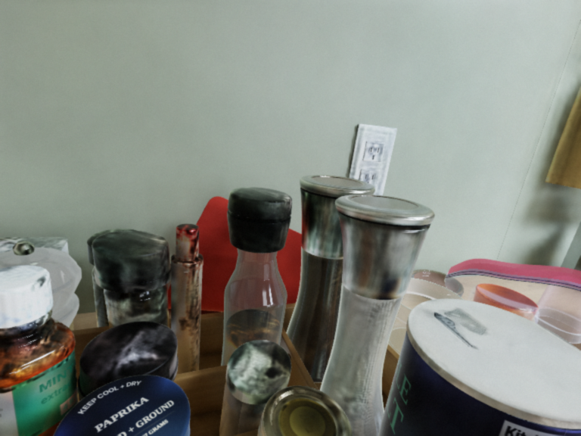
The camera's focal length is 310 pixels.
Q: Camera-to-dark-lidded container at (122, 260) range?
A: 21.2 cm
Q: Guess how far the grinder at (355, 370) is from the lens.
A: 22.7 cm
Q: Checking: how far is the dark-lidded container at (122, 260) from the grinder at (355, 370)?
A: 18.2 cm
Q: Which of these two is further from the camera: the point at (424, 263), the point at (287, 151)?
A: the point at (424, 263)
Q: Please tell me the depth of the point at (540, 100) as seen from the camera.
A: 56.2 cm
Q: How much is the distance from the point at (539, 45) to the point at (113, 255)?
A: 69.3 cm
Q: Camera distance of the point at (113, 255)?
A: 21.1 cm
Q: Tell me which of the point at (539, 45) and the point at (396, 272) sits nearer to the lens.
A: the point at (396, 272)
